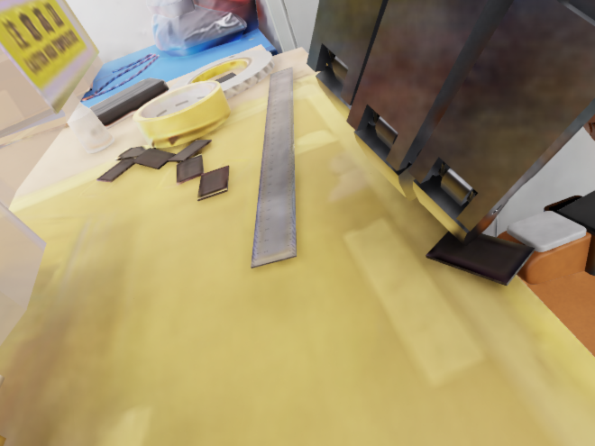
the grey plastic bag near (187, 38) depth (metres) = 0.717
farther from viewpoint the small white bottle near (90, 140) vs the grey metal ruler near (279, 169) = small white bottle
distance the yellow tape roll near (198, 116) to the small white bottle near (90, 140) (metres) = 0.144
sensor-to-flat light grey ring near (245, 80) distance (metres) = 0.450
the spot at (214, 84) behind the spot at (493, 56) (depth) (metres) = 0.304
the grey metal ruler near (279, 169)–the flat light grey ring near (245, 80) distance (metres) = 0.203
